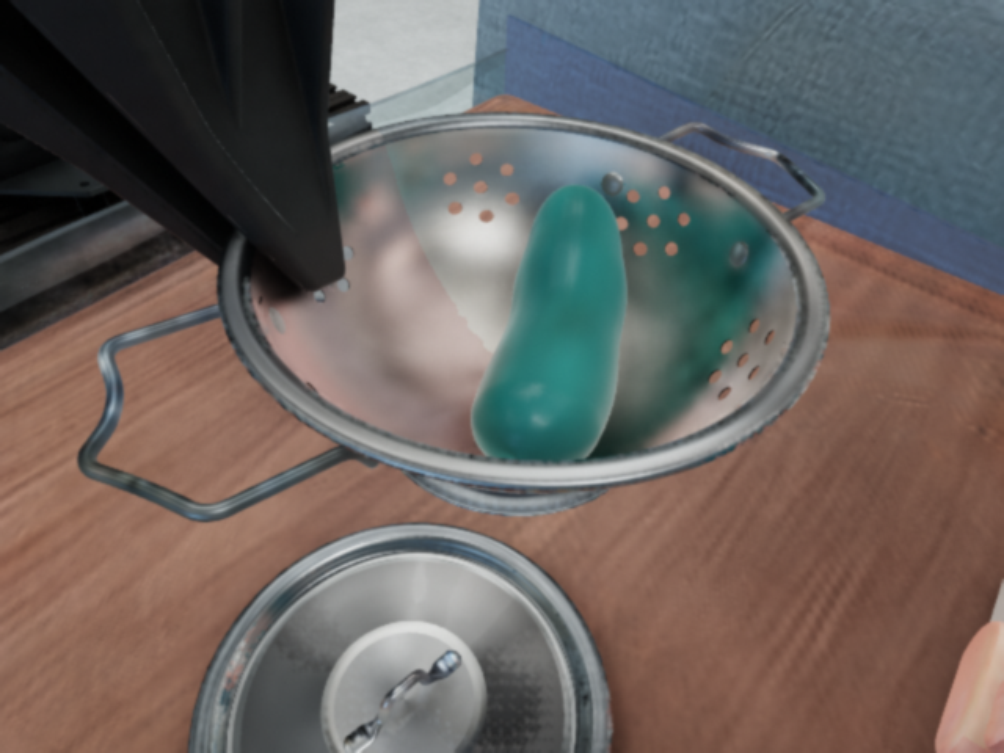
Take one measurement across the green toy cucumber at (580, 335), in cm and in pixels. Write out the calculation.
Actual size ≈ 2.1 cm
Edges: (510, 312), (619, 348)
Apparent size = √((619 − 510)² + (348 − 312)²) = 115 px
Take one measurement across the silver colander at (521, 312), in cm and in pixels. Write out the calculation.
Actual size ≈ 10.3 cm
Edges: (163, 320), (829, 307)
Apparent size = √((829 − 163)² + (320 − 307)²) = 666 px
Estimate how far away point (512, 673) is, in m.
0.178
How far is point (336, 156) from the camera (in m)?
0.139
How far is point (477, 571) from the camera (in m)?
0.199
